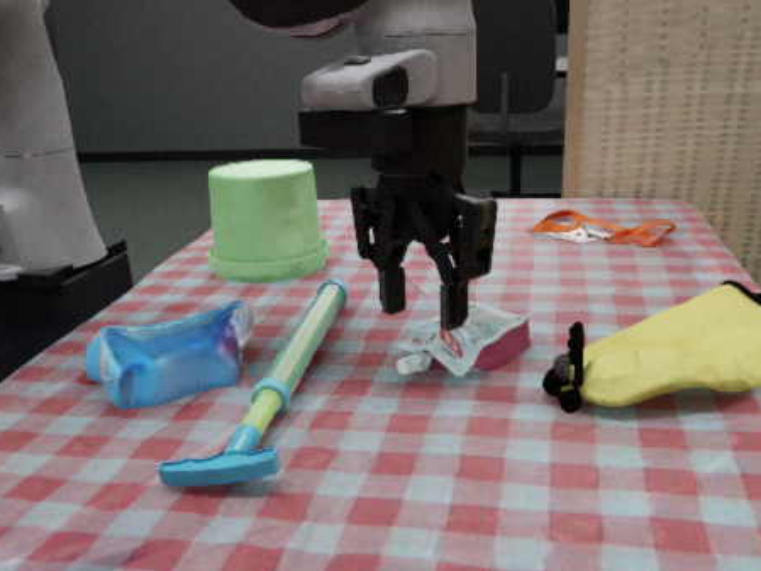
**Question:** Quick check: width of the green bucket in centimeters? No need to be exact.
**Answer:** 13 centimetres

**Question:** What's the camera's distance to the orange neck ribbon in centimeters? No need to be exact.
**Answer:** 109 centimetres

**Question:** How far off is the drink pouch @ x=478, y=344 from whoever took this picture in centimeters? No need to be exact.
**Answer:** 70 centimetres

